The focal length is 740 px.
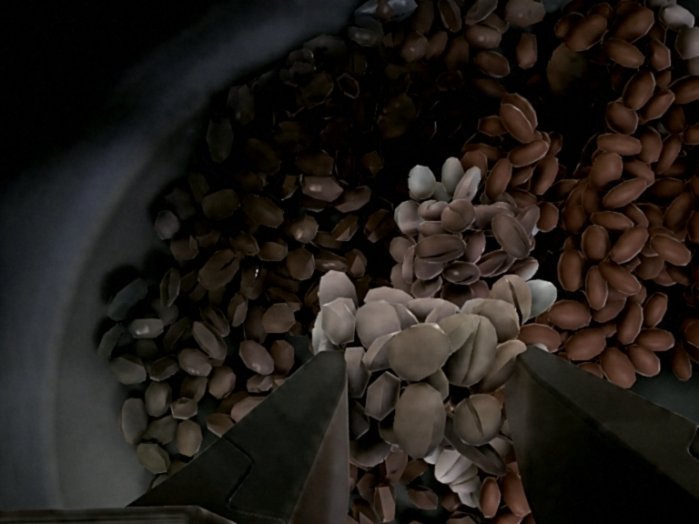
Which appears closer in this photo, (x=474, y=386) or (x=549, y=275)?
(x=474, y=386)

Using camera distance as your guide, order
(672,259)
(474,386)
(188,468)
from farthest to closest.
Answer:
1. (672,259)
2. (474,386)
3. (188,468)

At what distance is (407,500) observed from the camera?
18.1 cm

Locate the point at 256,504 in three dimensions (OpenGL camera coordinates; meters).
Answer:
(-0.008, -0.020, -0.062)

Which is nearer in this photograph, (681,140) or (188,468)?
(188,468)

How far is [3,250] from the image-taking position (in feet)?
0.560

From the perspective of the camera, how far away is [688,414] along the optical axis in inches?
7.19

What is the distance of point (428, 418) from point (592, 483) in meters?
0.021

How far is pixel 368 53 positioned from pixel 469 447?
11.3cm

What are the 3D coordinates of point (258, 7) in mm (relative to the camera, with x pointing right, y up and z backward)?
(-22, 61, -179)

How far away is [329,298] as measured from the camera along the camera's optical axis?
124 mm

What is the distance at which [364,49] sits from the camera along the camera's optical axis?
7.38 inches

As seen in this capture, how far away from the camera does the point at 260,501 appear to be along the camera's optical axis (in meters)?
0.062

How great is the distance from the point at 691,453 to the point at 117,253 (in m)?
0.147

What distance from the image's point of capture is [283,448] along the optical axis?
0.241ft

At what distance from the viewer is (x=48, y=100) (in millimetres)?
162

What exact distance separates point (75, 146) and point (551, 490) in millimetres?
135
